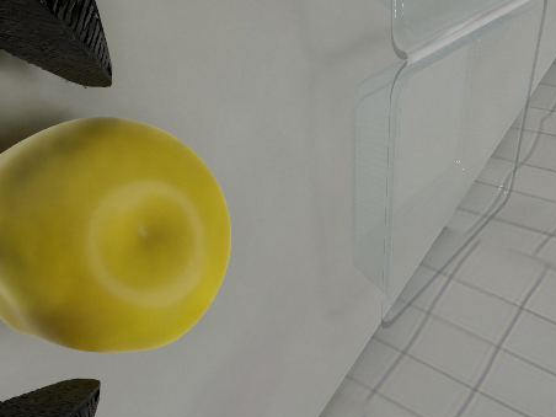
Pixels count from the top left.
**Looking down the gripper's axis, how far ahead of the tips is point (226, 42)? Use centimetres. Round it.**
6 cm

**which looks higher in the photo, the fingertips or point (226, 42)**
point (226, 42)

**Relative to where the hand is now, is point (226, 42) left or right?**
right

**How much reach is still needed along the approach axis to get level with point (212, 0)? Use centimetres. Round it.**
5 cm

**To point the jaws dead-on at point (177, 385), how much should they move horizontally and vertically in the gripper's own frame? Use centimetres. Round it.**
left by 2 cm, down by 8 cm

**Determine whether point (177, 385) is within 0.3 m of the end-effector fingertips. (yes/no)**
yes

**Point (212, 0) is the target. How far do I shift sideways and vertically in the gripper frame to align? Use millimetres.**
right by 19 mm, up by 103 mm

